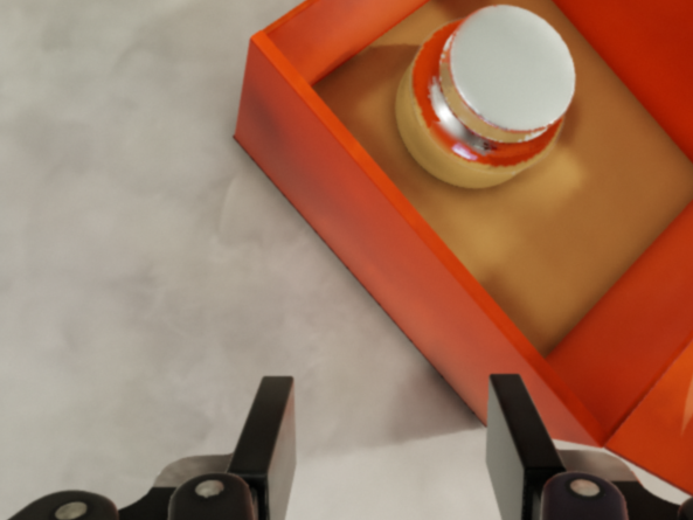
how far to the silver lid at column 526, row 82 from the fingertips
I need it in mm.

About 200 mm from the silver lid at column 526, row 82.

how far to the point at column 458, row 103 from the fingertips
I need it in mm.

About 182 mm from the point at column 458, row 103.

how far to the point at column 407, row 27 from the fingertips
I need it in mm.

About 267 mm from the point at column 407, row 27.

